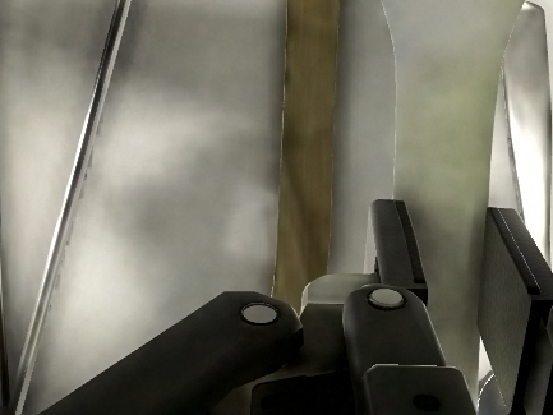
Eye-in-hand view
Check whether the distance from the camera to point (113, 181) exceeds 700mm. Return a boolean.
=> False
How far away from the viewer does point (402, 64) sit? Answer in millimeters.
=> 171mm.
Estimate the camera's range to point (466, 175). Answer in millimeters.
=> 165mm.
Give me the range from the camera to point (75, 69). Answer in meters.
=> 0.347m.
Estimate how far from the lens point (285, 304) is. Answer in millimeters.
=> 123mm.
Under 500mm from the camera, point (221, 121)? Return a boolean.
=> True
